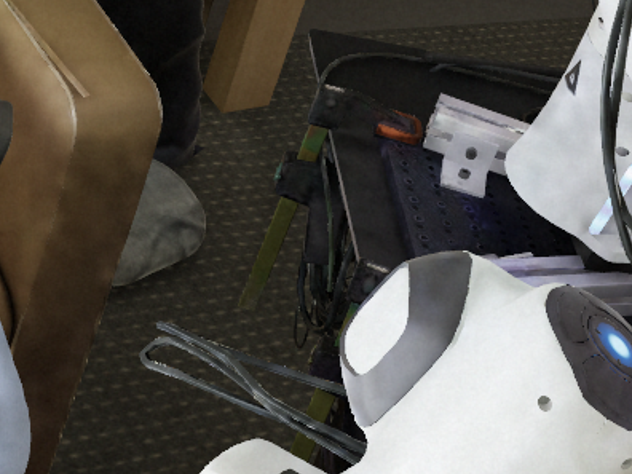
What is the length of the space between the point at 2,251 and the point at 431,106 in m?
0.449

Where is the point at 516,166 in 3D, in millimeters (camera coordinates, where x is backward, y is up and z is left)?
(-1452, 58, -165)

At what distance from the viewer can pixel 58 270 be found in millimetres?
1698

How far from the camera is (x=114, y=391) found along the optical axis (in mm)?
2282

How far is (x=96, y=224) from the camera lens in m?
1.682

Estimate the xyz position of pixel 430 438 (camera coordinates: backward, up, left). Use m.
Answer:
(-0.707, -0.081, -0.046)

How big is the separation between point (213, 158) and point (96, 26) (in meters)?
1.076

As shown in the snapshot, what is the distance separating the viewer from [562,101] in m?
1.412

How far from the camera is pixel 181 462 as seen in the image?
2221 millimetres

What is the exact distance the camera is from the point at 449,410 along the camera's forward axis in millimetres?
705

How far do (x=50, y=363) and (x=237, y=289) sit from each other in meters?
0.746

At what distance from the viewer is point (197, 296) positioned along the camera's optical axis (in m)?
2.484

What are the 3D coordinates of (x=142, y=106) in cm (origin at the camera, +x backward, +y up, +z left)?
(-162.5, 12.2, 16.2)

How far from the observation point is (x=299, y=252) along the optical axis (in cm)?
263.5

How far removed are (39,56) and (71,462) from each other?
2.316 ft

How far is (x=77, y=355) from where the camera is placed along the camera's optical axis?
5.930 ft
